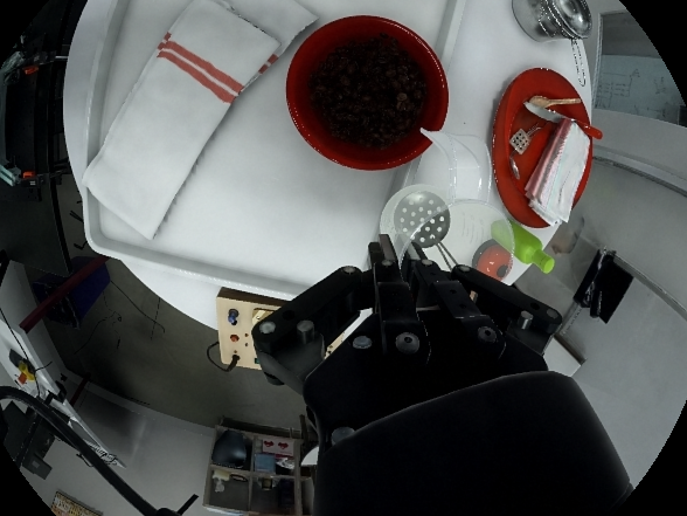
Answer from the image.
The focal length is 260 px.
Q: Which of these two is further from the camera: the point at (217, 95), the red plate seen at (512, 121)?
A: the red plate seen at (512, 121)
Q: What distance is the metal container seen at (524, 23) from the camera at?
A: 8.1 inches
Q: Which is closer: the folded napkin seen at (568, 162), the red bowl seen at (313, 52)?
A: the red bowl
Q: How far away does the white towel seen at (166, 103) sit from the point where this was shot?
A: 8.7 inches
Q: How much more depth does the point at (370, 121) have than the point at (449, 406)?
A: 9.3 inches
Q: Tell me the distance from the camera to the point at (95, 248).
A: 10.8 inches
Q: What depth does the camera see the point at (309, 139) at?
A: 9.0 inches
